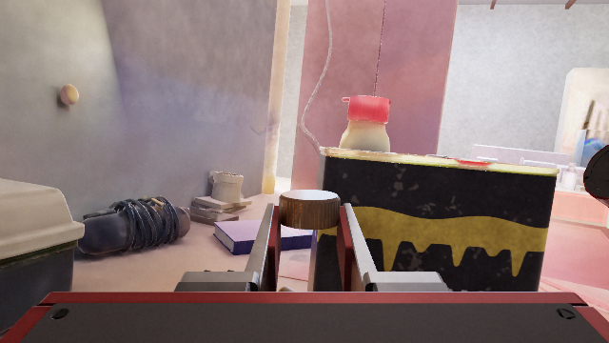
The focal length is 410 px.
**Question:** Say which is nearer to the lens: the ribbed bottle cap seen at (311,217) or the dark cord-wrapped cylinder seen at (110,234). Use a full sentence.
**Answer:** Of the ribbed bottle cap seen at (311,217) and the dark cord-wrapped cylinder seen at (110,234), the camera is closer to the ribbed bottle cap.

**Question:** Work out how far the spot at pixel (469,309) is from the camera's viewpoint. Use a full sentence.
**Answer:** From the viewpoint of this photo, the spot at pixel (469,309) is 11.4 cm away.

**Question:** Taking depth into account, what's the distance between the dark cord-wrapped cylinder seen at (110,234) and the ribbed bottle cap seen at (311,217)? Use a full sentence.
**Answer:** The real-world distance between the dark cord-wrapped cylinder seen at (110,234) and the ribbed bottle cap seen at (311,217) is approximately 61.3 cm.

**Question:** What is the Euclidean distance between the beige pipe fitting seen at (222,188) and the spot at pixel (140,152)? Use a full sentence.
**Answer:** The beige pipe fitting seen at (222,188) and the spot at pixel (140,152) sit about 26.8 cm from each other.

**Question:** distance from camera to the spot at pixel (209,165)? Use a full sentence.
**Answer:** Measured from the camera, the spot at pixel (209,165) is 109.9 cm away.

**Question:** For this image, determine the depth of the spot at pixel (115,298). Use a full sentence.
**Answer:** From the viewpoint of this photo, the spot at pixel (115,298) is 11.9 cm away.

